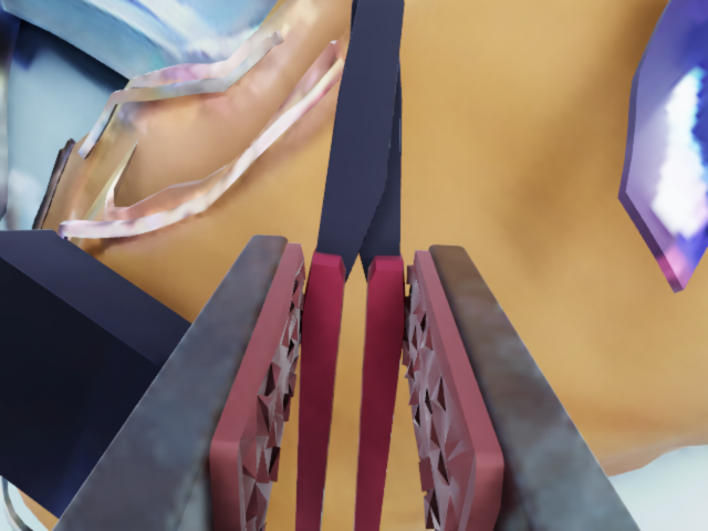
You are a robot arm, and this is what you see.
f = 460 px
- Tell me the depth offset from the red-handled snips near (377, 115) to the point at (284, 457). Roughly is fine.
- 8 cm
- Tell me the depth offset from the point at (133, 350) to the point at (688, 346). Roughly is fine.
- 3 cm
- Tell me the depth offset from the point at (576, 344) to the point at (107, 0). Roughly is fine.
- 4 cm
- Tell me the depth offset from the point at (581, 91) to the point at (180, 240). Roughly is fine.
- 2 cm
